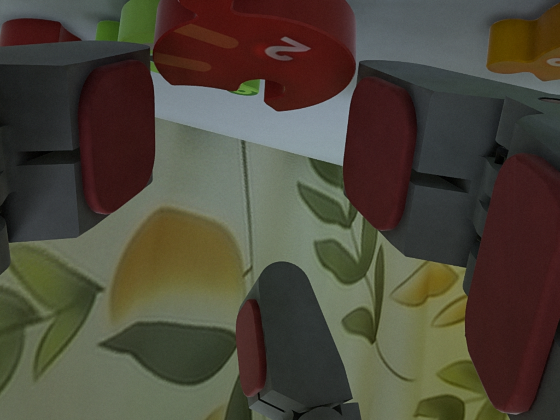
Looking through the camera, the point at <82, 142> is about ten centimetres away.
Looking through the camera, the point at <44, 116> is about ten centimetres away.
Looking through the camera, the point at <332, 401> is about seventeen centimetres away.
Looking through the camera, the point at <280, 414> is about nineteen centimetres away.
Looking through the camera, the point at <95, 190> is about eleven centimetres away.
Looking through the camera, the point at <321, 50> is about thirteen centimetres away.
